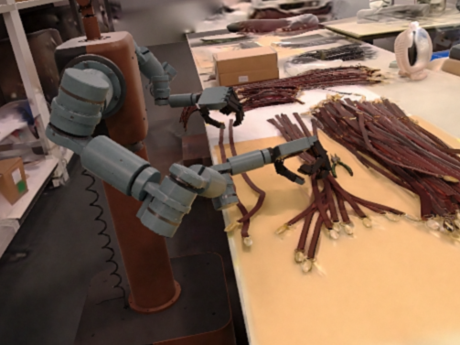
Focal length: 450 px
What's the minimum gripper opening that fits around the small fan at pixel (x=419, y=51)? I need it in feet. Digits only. 0.6
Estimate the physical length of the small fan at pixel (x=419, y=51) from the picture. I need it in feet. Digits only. 0.9
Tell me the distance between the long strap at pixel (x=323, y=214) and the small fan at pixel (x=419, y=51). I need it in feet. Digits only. 4.5
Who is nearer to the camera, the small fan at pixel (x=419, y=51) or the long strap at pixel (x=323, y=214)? long strap
